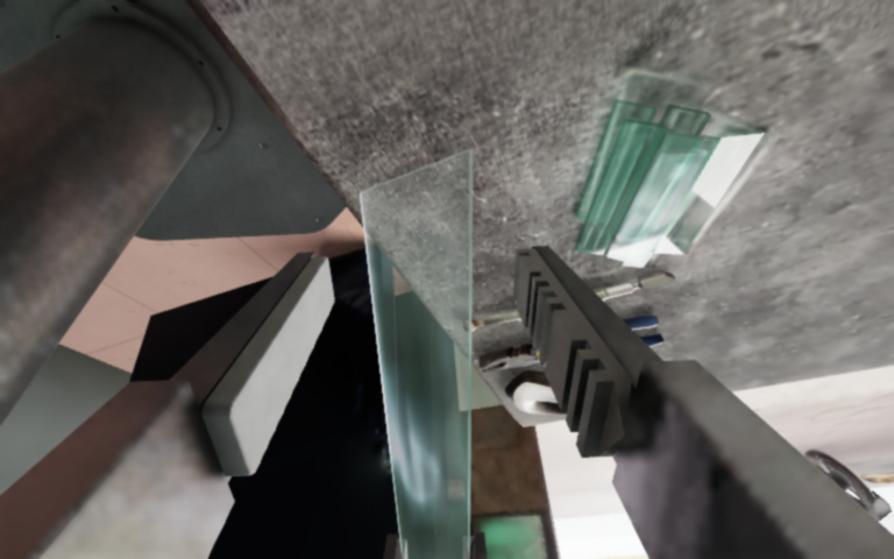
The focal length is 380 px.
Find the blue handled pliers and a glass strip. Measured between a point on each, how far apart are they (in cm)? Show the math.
Blue handled pliers: pixel (510, 359), depth ≈ 40.1 cm
Glass strip: pixel (412, 362), depth ≈ 10.3 cm
Offset in the image plane ≈ 9.9 cm
Depth offset = 40.1 − 10.3 = 29.8 cm
Straight-line distance = √(offset in the image plane² + depth offset²) = √(9.9² + 29.8²) = 31.4 cm
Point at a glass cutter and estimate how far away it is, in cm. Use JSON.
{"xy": [611, 291], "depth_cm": 32.5}
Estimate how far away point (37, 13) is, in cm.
44.3
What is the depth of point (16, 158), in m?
0.292
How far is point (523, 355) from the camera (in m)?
0.395
